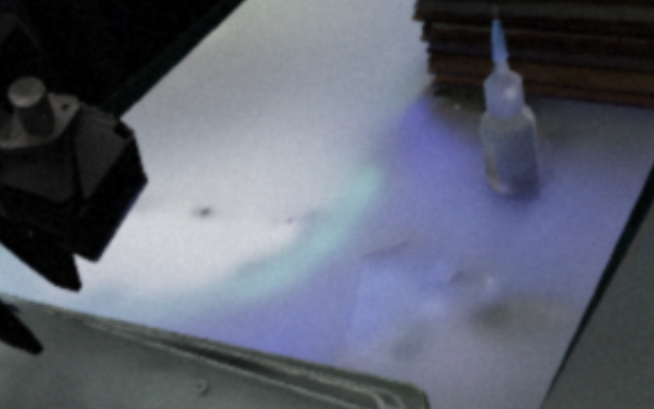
Of the two, the surface at (x=589, y=167) and the surface at (x=3, y=314), the one nearest the camera is the surface at (x=3, y=314).
The depth of the surface at (x=103, y=60) minus the depth of the surface at (x=198, y=348) comes out to 70.4 centimetres.
As the crow flies, the surface at (x=14, y=360) to the surface at (x=103, y=60) is 73.5 centimetres.
The glue bottle at (x=518, y=148) lies at roughly 49.3 centimetres from the camera.
As the crow flies, the glue bottle at (x=518, y=148) to the surface at (x=443, y=244) is 6.5 centimetres.
